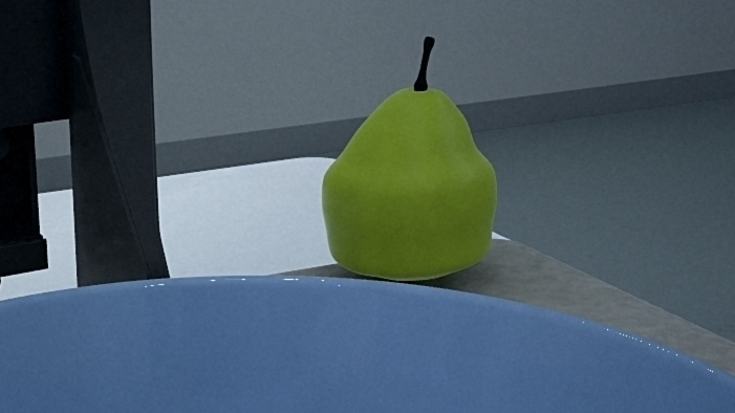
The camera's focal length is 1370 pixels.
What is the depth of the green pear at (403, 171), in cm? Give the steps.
Real span: about 6.3 cm
Opposite edges: (321, 209), (472, 140)
Span in the image = sqrt((472 - 321)^2 + (209 - 140)^2) = 166 px
Distance from the camera = focal length * real span / span in the image = 1370 * 6.3 / 166 = 52.0 cm
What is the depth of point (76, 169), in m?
0.366
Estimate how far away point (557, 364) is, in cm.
27.7
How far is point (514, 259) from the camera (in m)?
0.571
